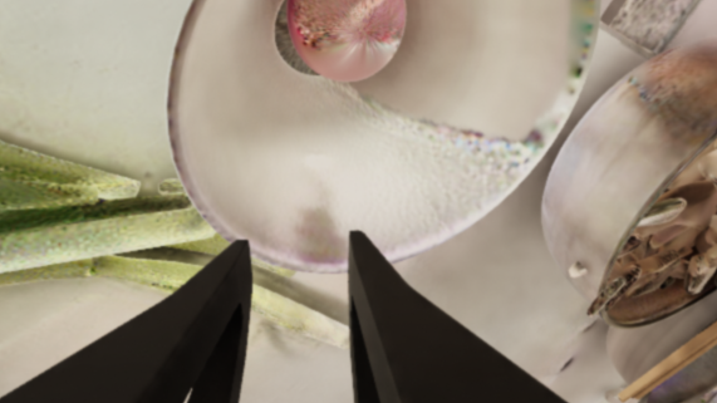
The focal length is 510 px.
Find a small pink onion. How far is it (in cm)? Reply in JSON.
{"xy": [366, 1], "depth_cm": 16.4}
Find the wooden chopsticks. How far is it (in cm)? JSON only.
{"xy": [690, 348], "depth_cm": 39.2}
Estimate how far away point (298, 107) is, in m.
0.199
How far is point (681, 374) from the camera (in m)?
0.535
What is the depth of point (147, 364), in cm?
6.3
